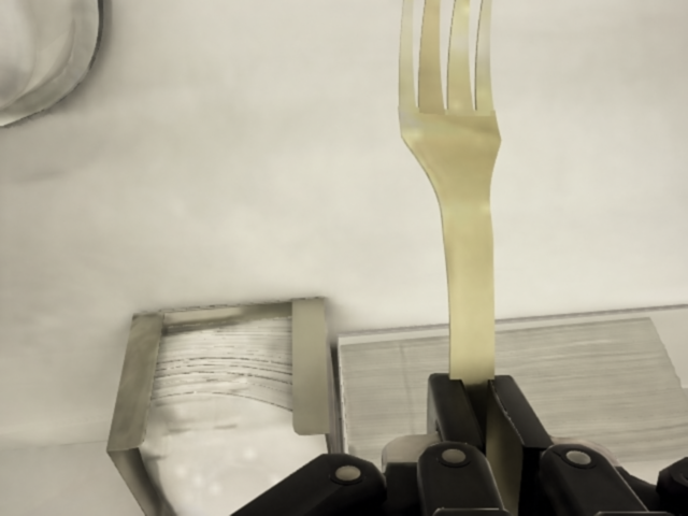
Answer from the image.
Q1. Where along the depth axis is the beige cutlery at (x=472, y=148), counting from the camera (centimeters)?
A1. About 16.9 cm

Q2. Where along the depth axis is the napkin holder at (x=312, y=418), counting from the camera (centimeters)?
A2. About 43.3 cm

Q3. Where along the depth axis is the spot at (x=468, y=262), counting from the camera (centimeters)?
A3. About 15.9 cm

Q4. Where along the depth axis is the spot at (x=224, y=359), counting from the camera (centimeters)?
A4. About 47.3 cm

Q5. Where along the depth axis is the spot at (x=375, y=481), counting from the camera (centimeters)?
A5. About 11.4 cm

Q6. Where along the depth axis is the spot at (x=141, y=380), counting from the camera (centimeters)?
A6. About 46.1 cm

